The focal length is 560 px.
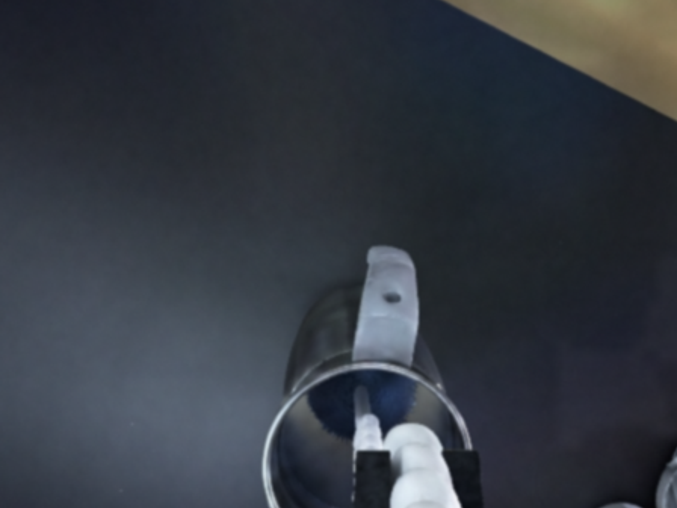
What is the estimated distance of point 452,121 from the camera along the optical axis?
1.435ft

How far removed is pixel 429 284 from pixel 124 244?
0.777 ft

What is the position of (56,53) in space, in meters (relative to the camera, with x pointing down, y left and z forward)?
(-0.144, 0.202, 0.440)

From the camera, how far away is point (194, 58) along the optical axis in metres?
0.439

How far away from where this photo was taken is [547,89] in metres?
0.435

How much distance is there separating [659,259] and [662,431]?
0.487 ft

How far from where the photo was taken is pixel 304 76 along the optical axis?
1.436 ft

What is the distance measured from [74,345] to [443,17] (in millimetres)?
378

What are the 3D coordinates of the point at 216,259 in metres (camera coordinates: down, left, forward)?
(0.005, 0.093, 0.446)

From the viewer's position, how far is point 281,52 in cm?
43.7

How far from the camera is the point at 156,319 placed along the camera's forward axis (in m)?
0.450

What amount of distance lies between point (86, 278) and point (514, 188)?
33.8cm

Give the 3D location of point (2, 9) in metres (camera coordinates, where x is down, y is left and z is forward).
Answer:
(-0.173, 0.238, 0.439)

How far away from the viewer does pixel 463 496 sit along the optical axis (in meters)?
0.098

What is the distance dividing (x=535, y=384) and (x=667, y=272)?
5.64 inches

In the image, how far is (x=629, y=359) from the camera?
17.53 inches

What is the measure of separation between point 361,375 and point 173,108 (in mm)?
265

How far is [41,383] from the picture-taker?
45.4 cm
